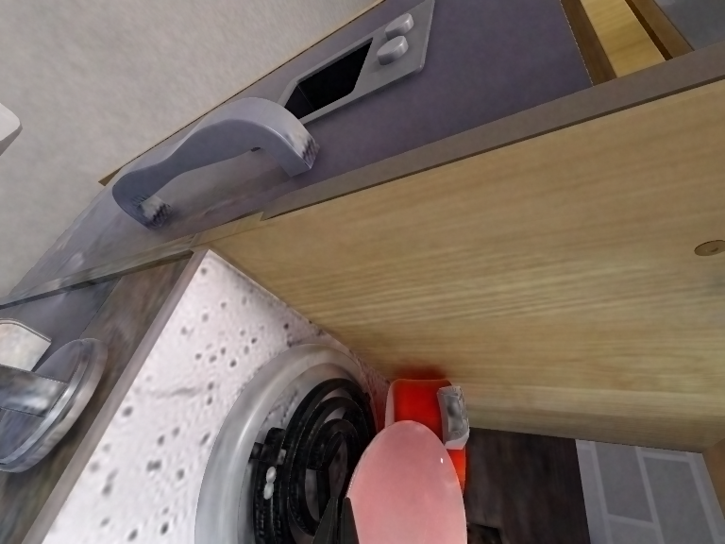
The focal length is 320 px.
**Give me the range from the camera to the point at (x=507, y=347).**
0.179m

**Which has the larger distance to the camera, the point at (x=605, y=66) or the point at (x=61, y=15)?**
The point at (x=61, y=15)

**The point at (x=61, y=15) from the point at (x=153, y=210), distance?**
0.708m

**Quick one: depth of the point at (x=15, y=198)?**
0.525m

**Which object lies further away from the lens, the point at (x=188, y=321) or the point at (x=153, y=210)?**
The point at (x=153, y=210)

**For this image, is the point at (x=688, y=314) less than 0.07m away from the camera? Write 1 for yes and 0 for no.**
0

